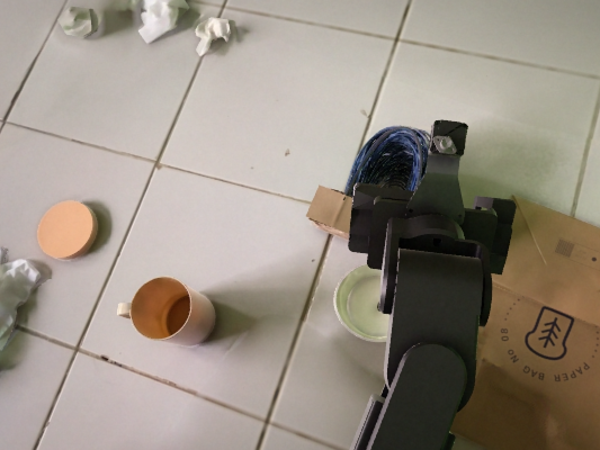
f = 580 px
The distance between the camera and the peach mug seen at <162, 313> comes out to 82.4 centimetres.
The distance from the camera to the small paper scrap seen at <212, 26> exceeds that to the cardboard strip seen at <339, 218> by 22.3 centimetres.
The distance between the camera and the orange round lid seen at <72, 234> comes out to 89.7 centimetres.
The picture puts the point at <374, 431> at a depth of 36.3 centimetres.
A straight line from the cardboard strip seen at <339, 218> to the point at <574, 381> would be 35.4 centimetres long.
